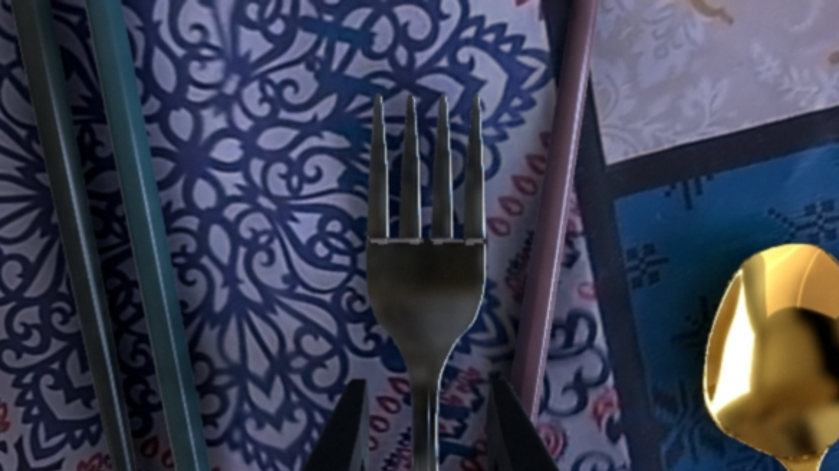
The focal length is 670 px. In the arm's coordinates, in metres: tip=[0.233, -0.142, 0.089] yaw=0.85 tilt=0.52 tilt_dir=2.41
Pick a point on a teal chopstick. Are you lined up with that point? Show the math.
Teal chopstick: pixel (135, 203)
Going straight down, the gripper lands at: (427, 384)
Error right in the image ≈ -0.058 m
Error up in the image ≈ 0.038 m
Image right, in the arm's axes = (cos(yaw), sin(yaw)) = (cos(0.85), sin(0.85)) = (0.660, 0.751)
Image up, in the arm's axes = (-sin(yaw), cos(yaw)) = (-0.751, 0.660)
Move = error right × image right + error up × image up = -0.058 × (0.660, 0.751) + 0.038 × (-0.751, 0.660) = (-0.067, -0.018) m
Target = tip + move = (0.233, -0.142) + (-0.067, -0.018) = (0.166, -0.160) m
Distance to move = √((-0.067)² + (-0.018)²) = 0.069 m
Lined up (within 0.02 m)? 0.069 ≥ 0.02, so no
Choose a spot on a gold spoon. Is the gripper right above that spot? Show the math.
Gold spoon: pixel (762, 394)
Going straight down, the gripper lands at: (427, 384)
Error right in the image ≈ 0.075 m
Error up in the image ≈ -0.005 m
Image right, in the arm's axes = (cos(yaw), sin(yaw)) = (cos(0.85), sin(0.85)) = (0.660, 0.751)
Image up, in the arm's axes = (-sin(yaw), cos(yaw)) = (-0.751, 0.660)
Move = error right × image right + error up × image up = 0.075 × (0.660, 0.751) + (-0.005) × (-0.751, 0.660) = (0.053, 0.053) m
Target = tip + move = (0.233, -0.142) + (0.053, 0.053) = (0.286, -0.089) m
Distance to move = √(0.053² + 0.053²) = 0.075 m
Lined up (within 0.02 m)? 0.075 ≥ 0.02, so no
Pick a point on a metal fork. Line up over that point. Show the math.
Metal fork: pixel (443, 285)
Going straight down, the gripper lands at: (427, 384)
Error right in the image ≈ 0.003 m
Error up in the image ≈ 0.020 m
Image right, in the arm's axes = (cos(yaw), sin(yaw)) = (cos(0.85), sin(0.85)) = (0.660, 0.751)
Image up, in the arm's axes = (-sin(yaw), cos(yaw)) = (-0.751, 0.660)
Move = error right × image right + error up × image up = 0.003 × (0.660, 0.751) + 0.020 × (-0.751, 0.660) = (-0.013, 0.015) m
Target = tip + move = (0.233, -0.142) + (-0.013, 0.015) = (0.220, -0.127) m
Distance to move = √((-0.013)² + 0.015²) = 0.01985 m
Lined up already (within 0.02 m)? 0.01985 < 0.02, so yes
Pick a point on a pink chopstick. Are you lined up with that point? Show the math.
Pink chopstick: pixel (543, 260)
Going straight down, the gripper lands at: (427, 384)
Error right in the image ≈ 0.024 m
Error up in the image ≈ 0.027 m
Image right, in the arm's axes = (cos(yaw), sin(yaw)) = (cos(0.85), sin(0.85)) = (0.660, 0.751)
Image up, in the arm's axes = (-sin(yaw), cos(yaw)) = (-0.751, 0.660)
Move = error right × image right + error up × image up = 0.024 × (0.660, 0.751) + 0.027 × (-0.751, 0.660) = (-0.004, 0.036) m
Target = tip + move = (0.233, -0.142) + (-0.004, 0.036) = (0.229, -0.106) m
Distance to move = √((-0.004)² + 0.036²) = 0.036 m
Lined up (within 0.02 m)? 0.036 ≥ 0.02, so no
